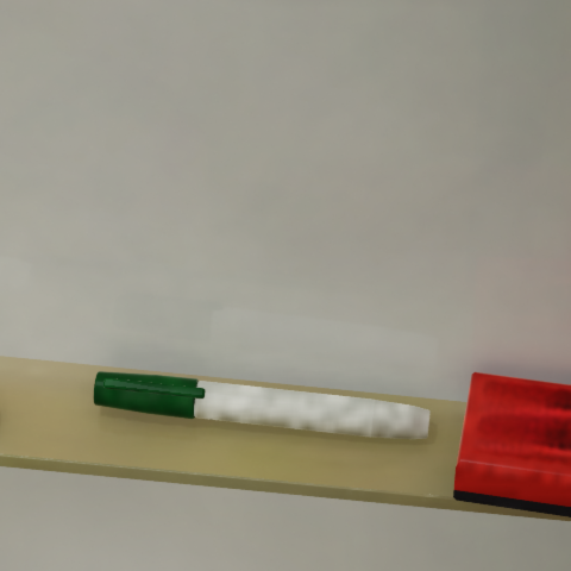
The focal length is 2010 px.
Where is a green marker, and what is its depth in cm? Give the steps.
Location: (230, 396)
Endpoints: (194, 398), (429, 424)
Size in the image = √((429 - 194)² + (424 - 398)²) = 236 px
Physical size ≈ 9.7 cm
Depth = focal length · physical size / size in the image = 2010 · 9.7 / 236 = 82.6 cm
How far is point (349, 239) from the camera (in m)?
0.789
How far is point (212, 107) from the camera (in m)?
0.752
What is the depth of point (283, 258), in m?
0.804
